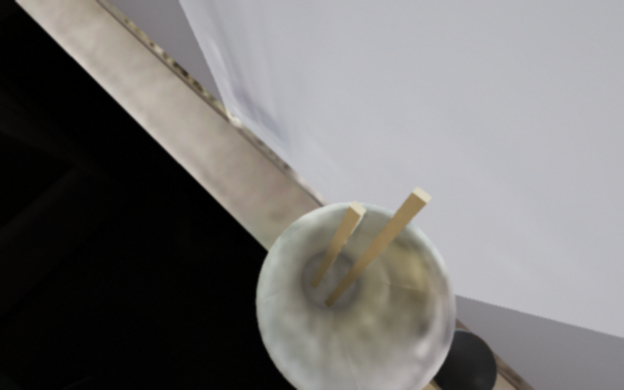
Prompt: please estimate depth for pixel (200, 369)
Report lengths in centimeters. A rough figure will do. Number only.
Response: 105

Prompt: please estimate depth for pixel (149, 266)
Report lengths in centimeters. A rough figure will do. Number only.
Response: 113

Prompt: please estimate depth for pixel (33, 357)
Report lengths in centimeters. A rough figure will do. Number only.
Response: 105

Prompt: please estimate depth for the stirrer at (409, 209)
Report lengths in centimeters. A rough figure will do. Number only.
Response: 13

